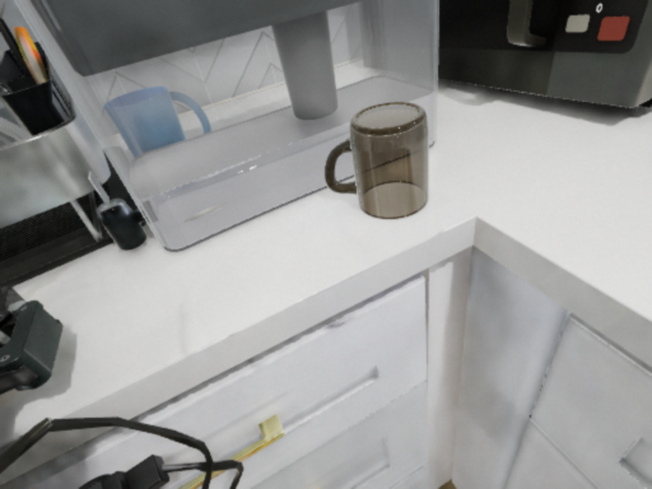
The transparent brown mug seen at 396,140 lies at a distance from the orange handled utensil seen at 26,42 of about 15.8 inches.
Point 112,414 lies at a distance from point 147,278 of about 4.9 inches.
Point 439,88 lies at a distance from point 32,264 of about 24.7 inches.
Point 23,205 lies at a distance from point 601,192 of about 20.9 inches.
